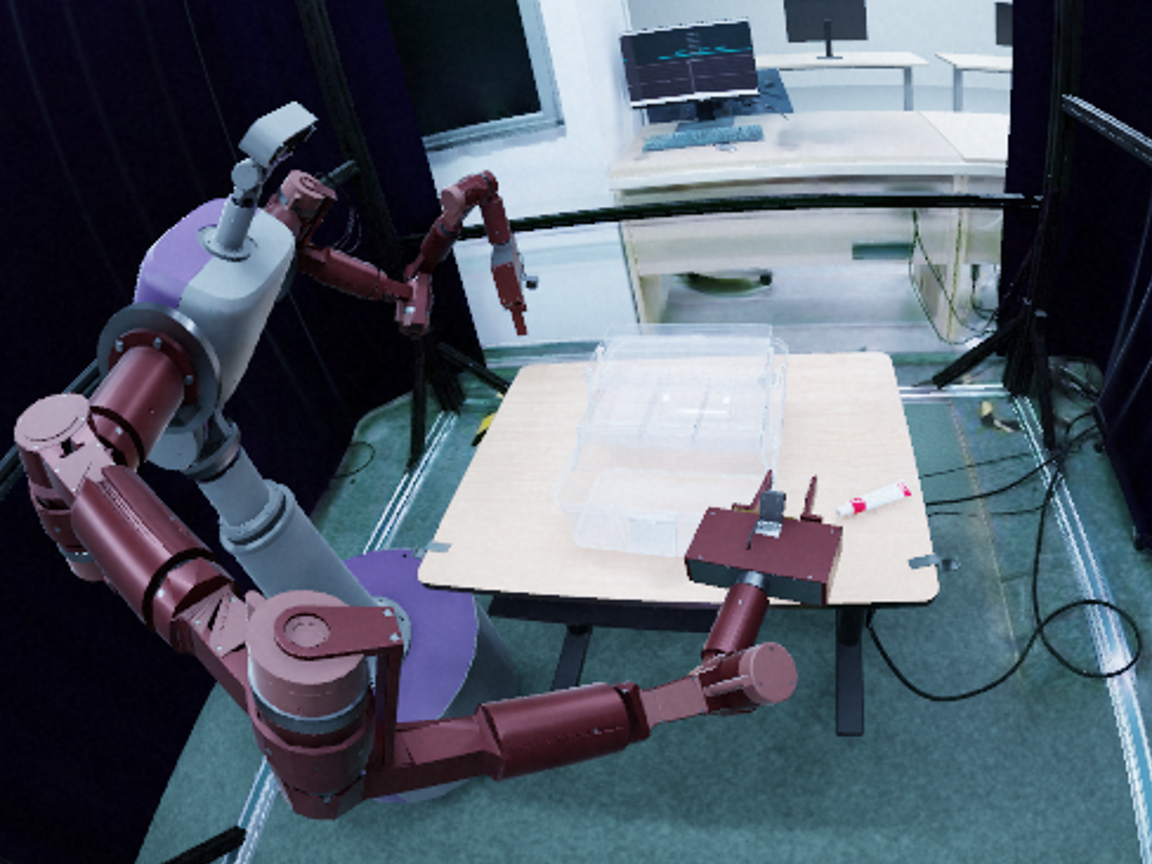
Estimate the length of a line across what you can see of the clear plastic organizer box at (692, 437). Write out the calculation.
Real span ≈ 30.5 cm
Edges: (576, 426), (778, 446)
Span in pixels = √((778 − 576)² + (446 − 426)²) = 203 px
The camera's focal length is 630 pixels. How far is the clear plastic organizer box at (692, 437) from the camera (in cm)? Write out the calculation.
Depth = focal length × real span ÷ span in pixels = 630 × 30.5 ÷ 203 = 94.7 cm
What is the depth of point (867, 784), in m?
1.105
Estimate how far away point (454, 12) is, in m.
1.658
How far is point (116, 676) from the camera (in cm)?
111.1
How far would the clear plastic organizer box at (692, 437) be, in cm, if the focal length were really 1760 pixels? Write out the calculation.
Depth = focal length × real span ÷ span in pixels = 1760 × 30.5 ÷ 203 = 264.4 cm
